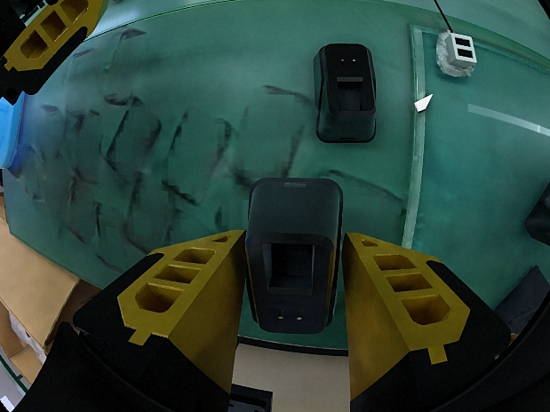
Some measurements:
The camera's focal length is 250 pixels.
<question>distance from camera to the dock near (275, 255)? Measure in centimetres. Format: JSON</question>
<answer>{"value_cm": 8.7}</answer>
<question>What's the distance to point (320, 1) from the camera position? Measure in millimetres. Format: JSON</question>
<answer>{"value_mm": 140}</answer>
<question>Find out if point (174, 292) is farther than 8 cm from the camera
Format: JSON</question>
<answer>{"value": false}</answer>
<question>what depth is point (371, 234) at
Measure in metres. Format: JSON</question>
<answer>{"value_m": 0.172}</answer>
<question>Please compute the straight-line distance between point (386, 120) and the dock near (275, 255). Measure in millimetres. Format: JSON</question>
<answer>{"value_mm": 127}</answer>
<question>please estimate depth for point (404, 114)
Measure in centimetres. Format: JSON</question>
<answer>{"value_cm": 14.9}</answer>
